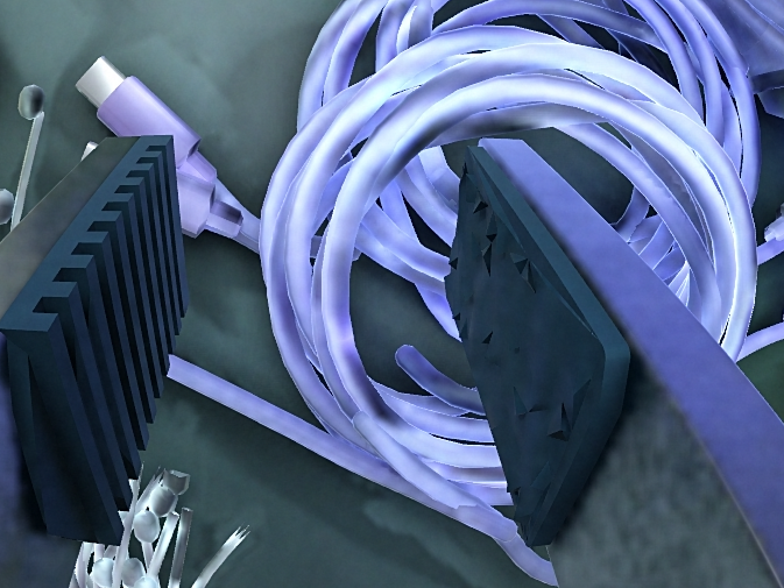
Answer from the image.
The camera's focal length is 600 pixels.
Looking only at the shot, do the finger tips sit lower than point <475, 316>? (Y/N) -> N
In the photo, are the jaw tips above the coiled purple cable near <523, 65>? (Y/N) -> N
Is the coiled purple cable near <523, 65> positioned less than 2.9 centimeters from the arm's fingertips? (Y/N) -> N
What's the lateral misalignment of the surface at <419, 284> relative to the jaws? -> Right by 1.9 centimeters
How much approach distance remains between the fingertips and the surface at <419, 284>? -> 2.0 centimeters
